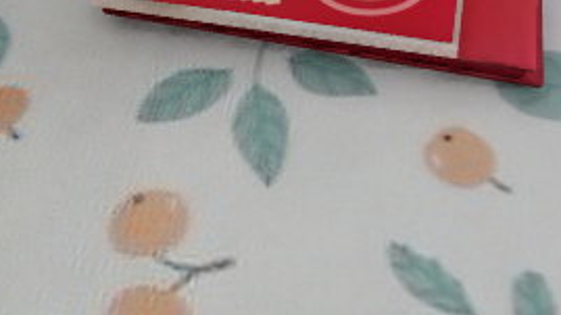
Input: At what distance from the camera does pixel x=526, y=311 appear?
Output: 112 millimetres.
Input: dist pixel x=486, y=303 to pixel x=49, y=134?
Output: 149 millimetres.
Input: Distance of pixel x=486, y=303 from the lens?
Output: 114 millimetres.
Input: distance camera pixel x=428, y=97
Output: 144 millimetres.
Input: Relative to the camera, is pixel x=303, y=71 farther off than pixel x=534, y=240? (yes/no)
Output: Yes.
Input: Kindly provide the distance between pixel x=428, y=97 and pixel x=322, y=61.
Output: 41 millimetres.
